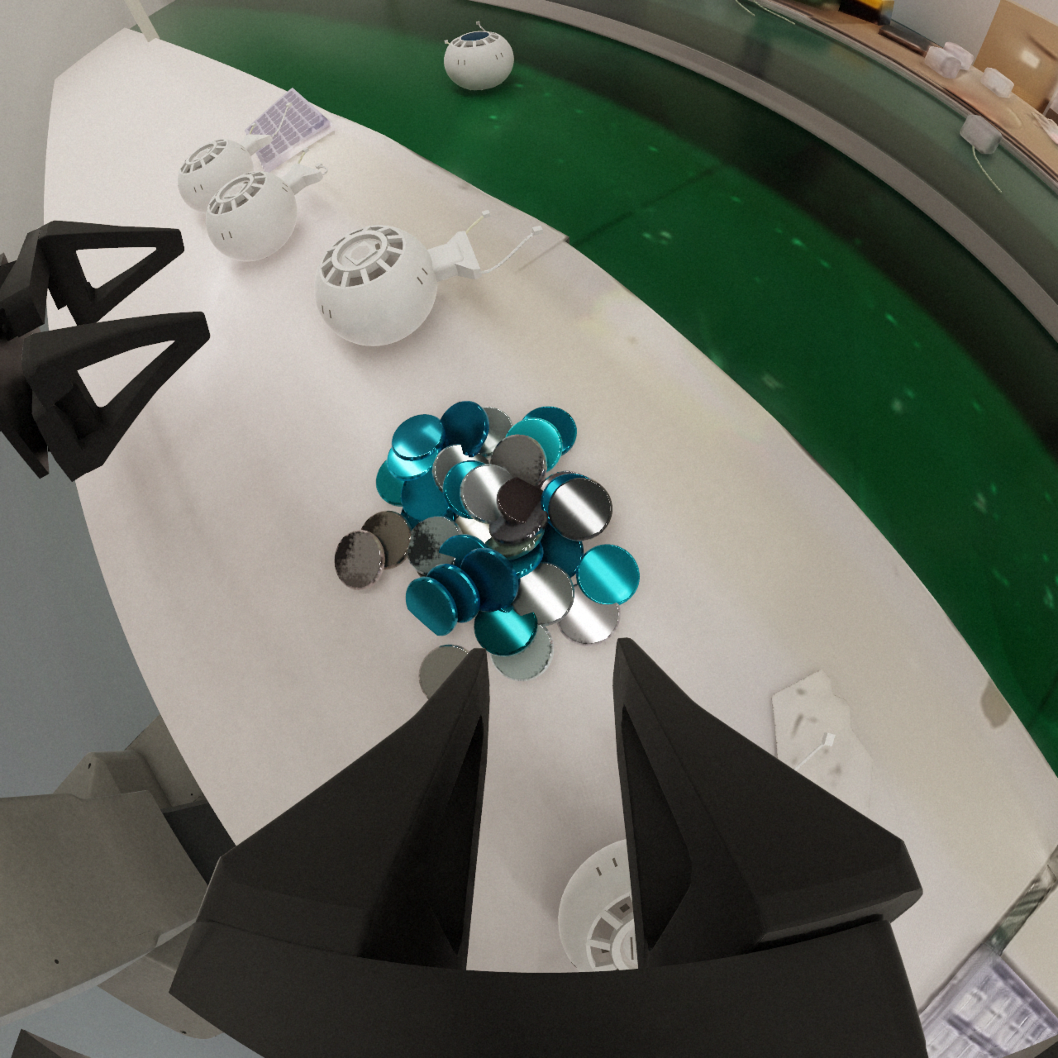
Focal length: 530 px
(1) Measure the width of the mirror disc at (604, 584) from the image. [cm] Tell me briefly.
Solution: The mirror disc at (604, 584): about 2.7 cm.
